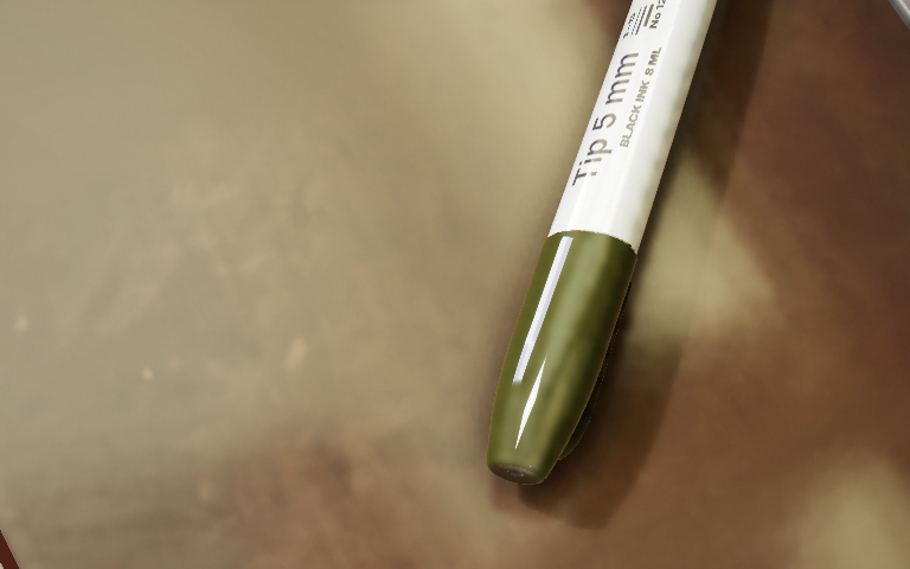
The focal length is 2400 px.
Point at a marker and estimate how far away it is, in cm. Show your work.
Pixel: (658, 84)
Edges: (594, 106), (675, 132)
Apparent size = sqrt((675 - 594)^2 + (132 - 106)^2) = 85 px
Physical size: about 1.8 cm
Depth = focal length * physical size / apparent size = 2400 * 1.8 / 85 = 50.8 cm
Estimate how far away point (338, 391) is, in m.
0.49
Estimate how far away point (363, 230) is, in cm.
50.1
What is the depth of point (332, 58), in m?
0.52
